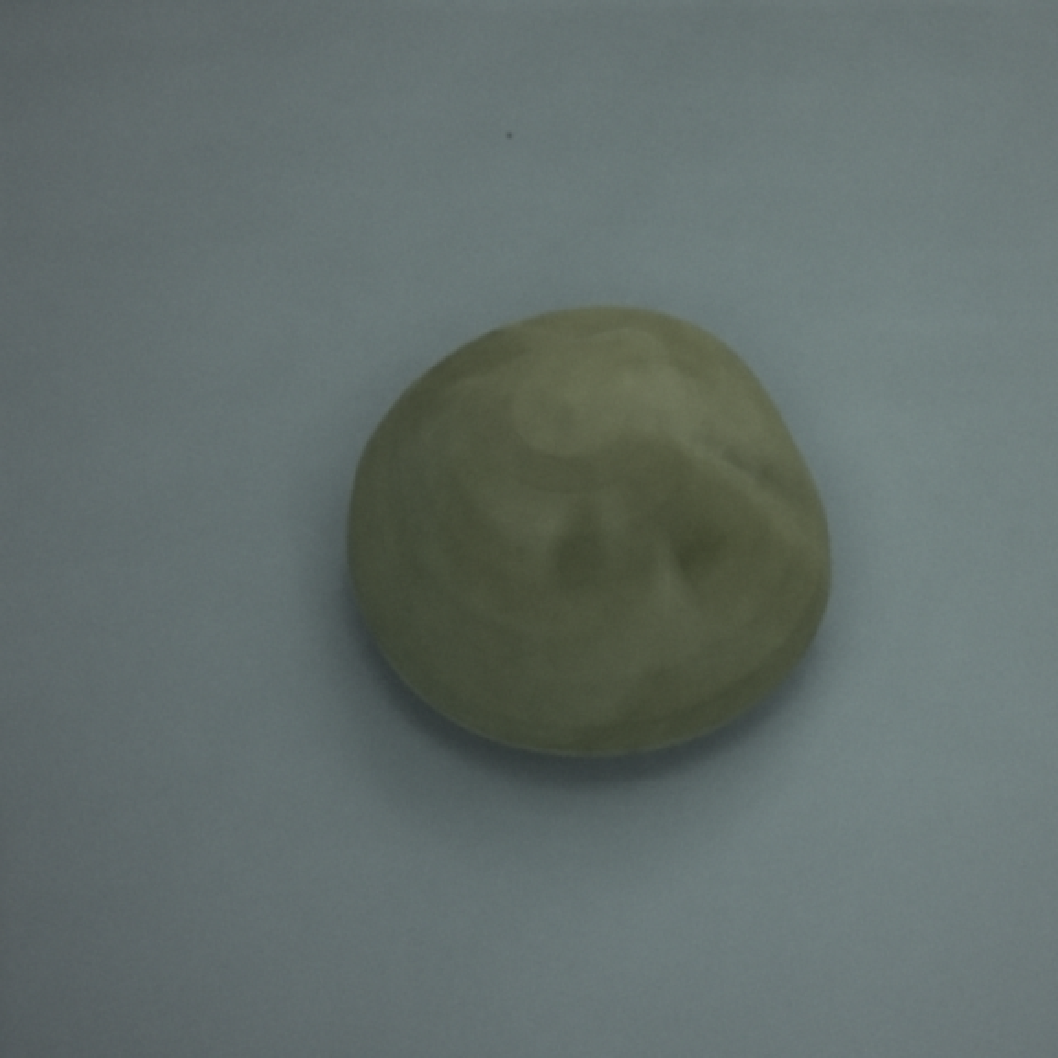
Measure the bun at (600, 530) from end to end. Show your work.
True size: about 5.9 cm
Edge pixels: (377, 642), (791, 435)
Size in the image = sqrt((791 - 377)^2 + (642 - 435)^2) = 463 px
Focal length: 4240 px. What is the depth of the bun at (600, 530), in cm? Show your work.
Distance from the camera = focal length * true size / size in the image = 4240 * 5.9 / 463 = 54.0 cm
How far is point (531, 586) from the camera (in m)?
0.52
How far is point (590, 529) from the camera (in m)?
0.52
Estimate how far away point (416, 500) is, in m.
0.53
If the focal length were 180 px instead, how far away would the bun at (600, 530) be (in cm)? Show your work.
Distance from the camera = focal length * true size / size in the image = 180 * 5.9 / 463 = 2.3 cm
